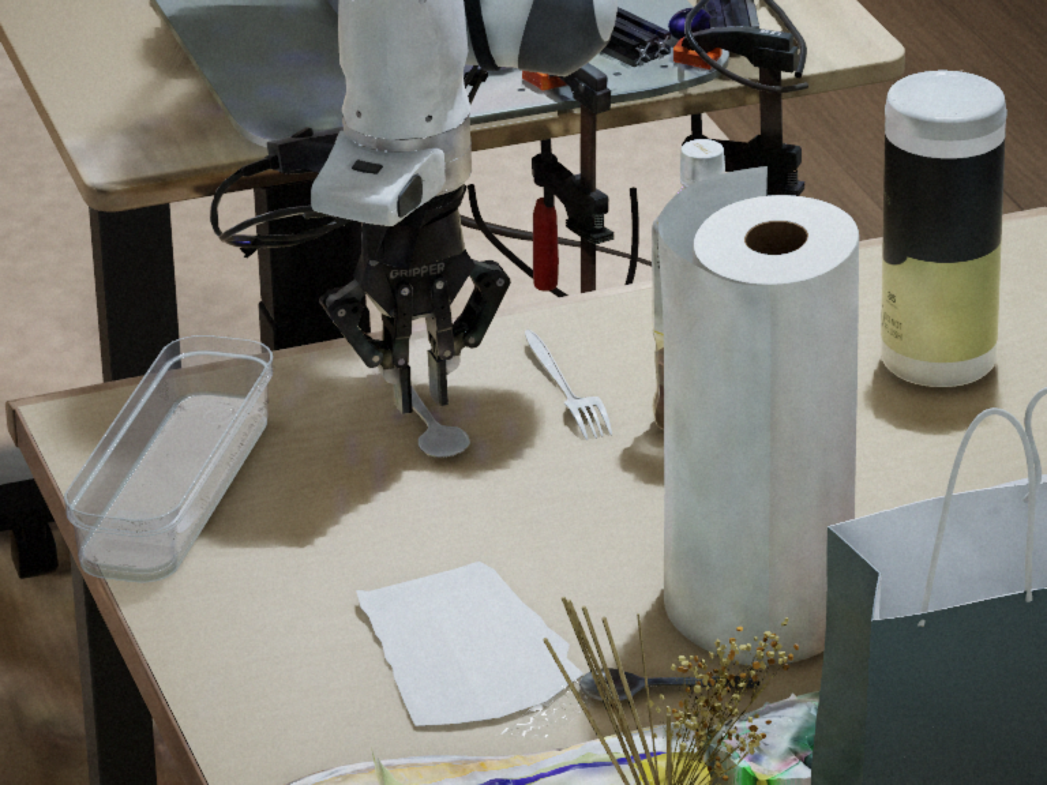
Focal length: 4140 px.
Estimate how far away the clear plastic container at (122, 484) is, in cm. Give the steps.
True size ≈ 9.1 cm
Edges: (114, 420), (226, 489)
Size in the image = √((226 − 114)² + (489 − 420)²) = 132 px
Depth = focal length × true size / size in the image = 4140 × 9.1 / 132 = 285.4 cm
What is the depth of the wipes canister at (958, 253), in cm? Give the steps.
True size ≈ 8.4 cm
Edges: (882, 251), (1000, 255)
Size in the image = √((1000 − 882)² + (255 − 251)²) = 118 px
Depth = focal length × true size / size in the image = 4140 × 8.4 / 118 = 294.7 cm
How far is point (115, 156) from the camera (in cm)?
322.5
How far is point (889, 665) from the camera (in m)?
2.255
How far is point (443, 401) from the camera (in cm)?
293.3
